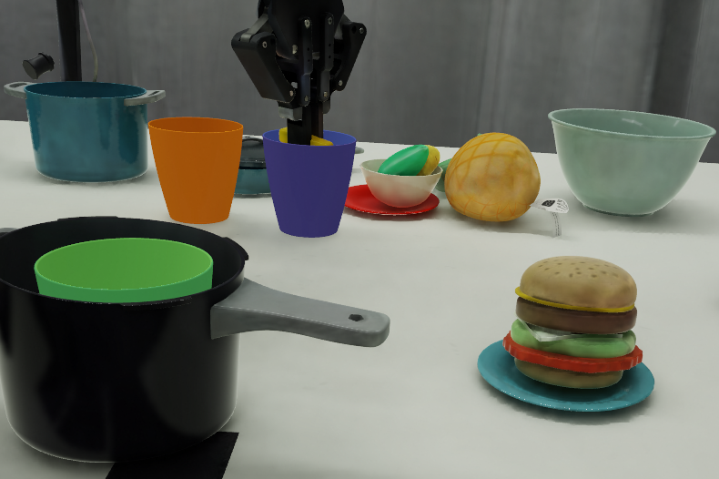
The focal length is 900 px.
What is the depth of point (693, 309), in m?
0.668
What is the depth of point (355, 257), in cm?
72.4
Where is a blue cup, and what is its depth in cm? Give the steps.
Pixel: (297, 171)
Endpoints: (307, 237), (309, 145)
Size in the image = √((309 - 307)² + (237 - 145)²) = 92 px
Physical size ≈ 8.0 cm
Depth = focal length × physical size / size in the image = 900 × 8.0 / 92 = 78.3 cm
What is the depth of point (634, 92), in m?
1.417
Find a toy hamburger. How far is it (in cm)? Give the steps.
Pixel: (586, 286)
Endpoints: (522, 274), (636, 287)
Size in the image = √((636 - 522)² + (287 - 274)²) = 115 px
Physical size ≈ 6.5 cm
Depth = focal length × physical size / size in the image = 900 × 6.5 / 115 = 50.9 cm
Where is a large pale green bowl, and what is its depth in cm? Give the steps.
Pixel: (623, 180)
Endpoints: (558, 156), (694, 170)
Size in the image = √((694 - 558)² + (170 - 156)²) = 137 px
Physical size ≈ 13.5 cm
Depth = focal length × physical size / size in the image = 900 × 13.5 / 137 = 88.7 cm
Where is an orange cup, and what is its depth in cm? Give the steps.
Pixel: (205, 191)
Endpoints: (156, 170), (238, 170)
Size in the image = 238 - 156 = 82 px
Physical size ≈ 6.7 cm
Depth = focal length × physical size / size in the image = 900 × 6.7 / 82 = 73.5 cm
